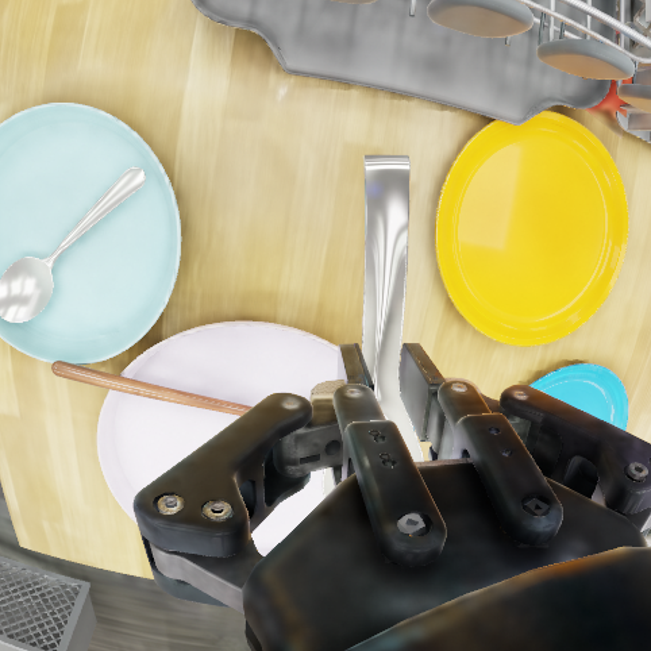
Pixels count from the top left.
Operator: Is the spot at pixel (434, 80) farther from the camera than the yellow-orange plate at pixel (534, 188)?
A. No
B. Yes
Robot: A
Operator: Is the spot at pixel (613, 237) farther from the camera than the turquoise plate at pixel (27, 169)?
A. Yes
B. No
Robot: A
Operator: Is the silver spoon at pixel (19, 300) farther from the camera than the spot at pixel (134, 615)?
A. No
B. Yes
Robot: A
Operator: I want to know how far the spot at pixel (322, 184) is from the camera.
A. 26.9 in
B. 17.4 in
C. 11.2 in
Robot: C
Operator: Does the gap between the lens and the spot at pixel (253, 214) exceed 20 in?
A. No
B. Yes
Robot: A
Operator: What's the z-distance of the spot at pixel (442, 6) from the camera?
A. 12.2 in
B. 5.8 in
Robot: B
